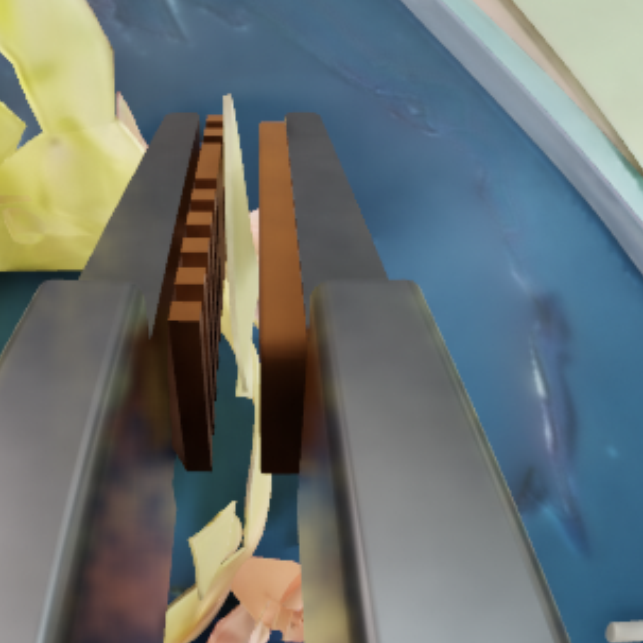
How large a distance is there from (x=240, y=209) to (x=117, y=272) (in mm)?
23

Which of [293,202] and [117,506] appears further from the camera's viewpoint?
[293,202]

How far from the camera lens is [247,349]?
0.078m

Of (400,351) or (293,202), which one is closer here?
(400,351)

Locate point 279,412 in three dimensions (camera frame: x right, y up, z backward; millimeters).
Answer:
(-3, -6, -44)

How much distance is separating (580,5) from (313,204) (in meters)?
0.253

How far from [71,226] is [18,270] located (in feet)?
0.121

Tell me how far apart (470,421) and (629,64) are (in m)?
0.256

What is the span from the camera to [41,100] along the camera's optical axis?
0.123 m

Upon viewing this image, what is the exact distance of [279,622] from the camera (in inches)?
5.17

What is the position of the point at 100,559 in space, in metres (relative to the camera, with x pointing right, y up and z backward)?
(-0.009, -0.011, -0.025)

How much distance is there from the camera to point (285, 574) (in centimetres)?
13.3

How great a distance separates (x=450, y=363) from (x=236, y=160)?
0.035 metres

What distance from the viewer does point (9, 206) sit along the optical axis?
171 millimetres

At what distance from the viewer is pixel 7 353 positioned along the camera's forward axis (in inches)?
1.19

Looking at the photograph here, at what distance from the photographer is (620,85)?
223 mm

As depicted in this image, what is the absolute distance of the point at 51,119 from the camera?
0.132 meters

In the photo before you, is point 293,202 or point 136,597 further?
point 293,202

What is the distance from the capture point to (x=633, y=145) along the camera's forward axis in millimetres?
213

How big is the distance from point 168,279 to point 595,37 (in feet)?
0.830

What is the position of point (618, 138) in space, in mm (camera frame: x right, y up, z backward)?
(116, 65, -220)
